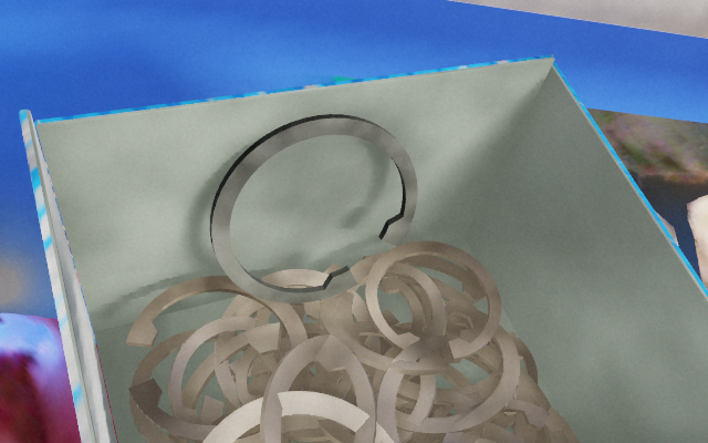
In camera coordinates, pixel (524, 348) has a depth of twenty-eight centimetres.
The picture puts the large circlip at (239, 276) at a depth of twenty-four centimetres.
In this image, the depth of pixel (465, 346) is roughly twenty-six centimetres.
